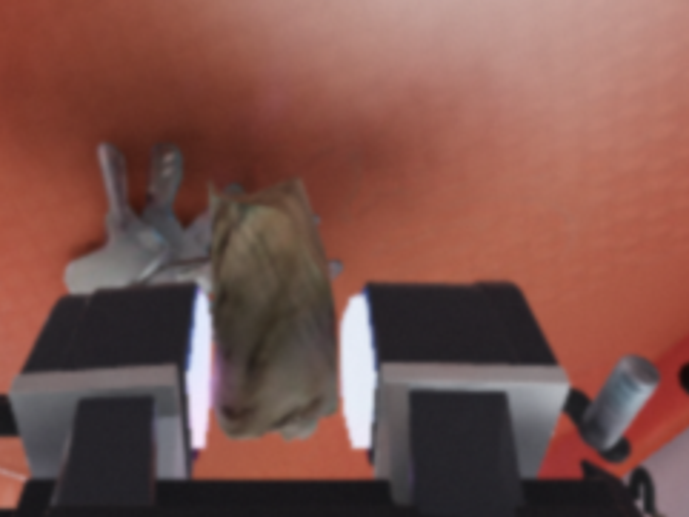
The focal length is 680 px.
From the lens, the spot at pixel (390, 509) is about 8.9 cm away.
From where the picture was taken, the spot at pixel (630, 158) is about 19.2 cm away.
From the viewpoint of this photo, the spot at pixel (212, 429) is 24.7 cm away.
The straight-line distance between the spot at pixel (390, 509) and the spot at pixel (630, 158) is 13.8 cm.
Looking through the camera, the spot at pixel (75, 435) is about 9.3 cm away.
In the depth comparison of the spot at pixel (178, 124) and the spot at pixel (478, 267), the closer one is the spot at pixel (178, 124).
